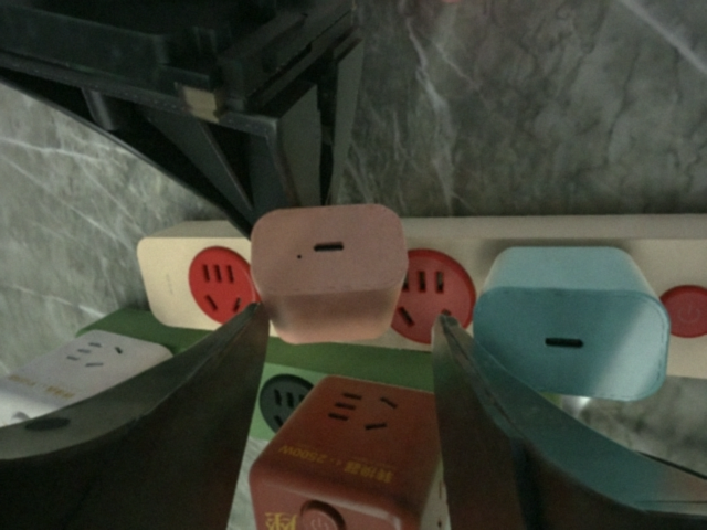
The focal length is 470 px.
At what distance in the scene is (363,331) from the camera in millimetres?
153

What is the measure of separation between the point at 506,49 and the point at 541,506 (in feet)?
0.487

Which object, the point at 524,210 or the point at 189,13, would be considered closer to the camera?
the point at 189,13

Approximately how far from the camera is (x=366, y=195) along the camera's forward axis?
0.200m

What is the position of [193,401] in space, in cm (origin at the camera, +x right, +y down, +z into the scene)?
(-3.1, 2.6, 9.1)

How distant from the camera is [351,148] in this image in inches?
7.69

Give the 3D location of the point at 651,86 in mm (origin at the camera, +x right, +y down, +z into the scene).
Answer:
(95, -57, 151)

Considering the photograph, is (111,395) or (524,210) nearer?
(111,395)

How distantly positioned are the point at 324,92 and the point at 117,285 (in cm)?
20.5

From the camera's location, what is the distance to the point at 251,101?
99mm

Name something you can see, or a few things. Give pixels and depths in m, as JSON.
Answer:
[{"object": "light blue plug", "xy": [551, 338], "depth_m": 0.114}, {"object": "salmon pink plug", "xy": [338, 262], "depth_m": 0.127}]

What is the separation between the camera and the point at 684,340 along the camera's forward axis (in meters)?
0.144

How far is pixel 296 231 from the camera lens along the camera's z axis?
5.16 inches

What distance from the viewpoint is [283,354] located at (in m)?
0.218

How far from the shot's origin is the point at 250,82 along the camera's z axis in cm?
9.7

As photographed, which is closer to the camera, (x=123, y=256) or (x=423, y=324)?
(x=423, y=324)

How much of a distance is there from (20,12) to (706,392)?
23.7cm
